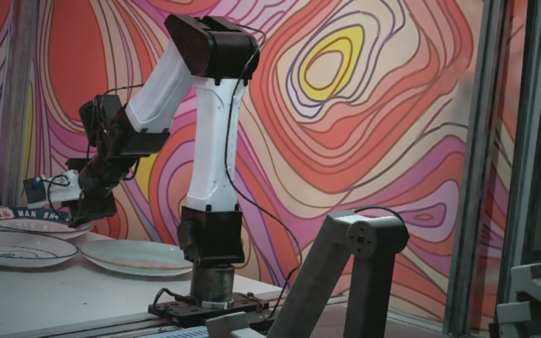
(1) Give me the depth of the pale green plate at (141, 253).
(A) 10.8 ft
(B) 39.9 ft
(C) 20.8 ft
Solution: (A) 10.8 ft
(2) What's the straight distance from the spot at (207, 316) over to the pale green plate at (141, 253)?
(A) 0.8 ft
(B) 1.3 ft
Solution: (B) 1.3 ft
(3) How far away from the viewer does the spot at (206, 314) sit?
(A) 9.6 ft
(B) 16.0 ft
Solution: (A) 9.6 ft
(4) Estimate the camera's range to the white plate at (39, 253).
(A) 10.6 ft
(B) 5.3 ft
Solution: (A) 10.6 ft
(5) Is the spot at (207, 316) less than 5 ft from the camera?
(A) Yes
(B) No
Solution: (B) No
